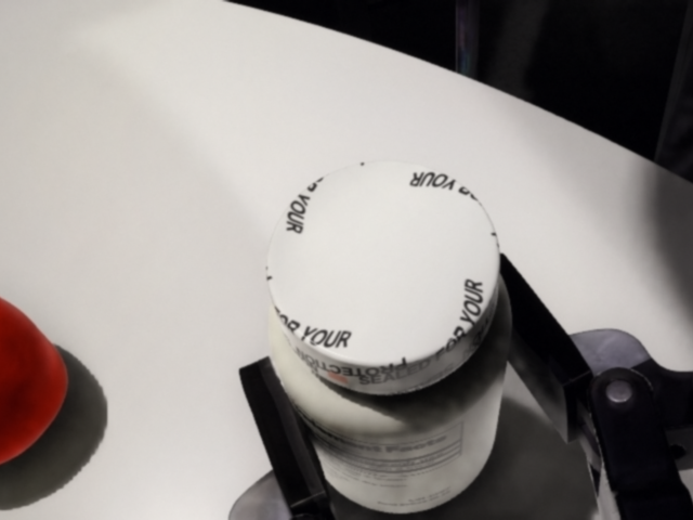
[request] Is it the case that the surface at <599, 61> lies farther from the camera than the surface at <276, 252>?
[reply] yes
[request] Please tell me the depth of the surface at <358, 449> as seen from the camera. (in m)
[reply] 0.178
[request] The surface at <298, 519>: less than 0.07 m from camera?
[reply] no
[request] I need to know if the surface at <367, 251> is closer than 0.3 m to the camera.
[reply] yes
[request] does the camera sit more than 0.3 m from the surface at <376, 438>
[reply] no
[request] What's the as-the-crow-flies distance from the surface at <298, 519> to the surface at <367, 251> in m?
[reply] 0.048
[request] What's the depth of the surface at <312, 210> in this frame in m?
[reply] 0.164
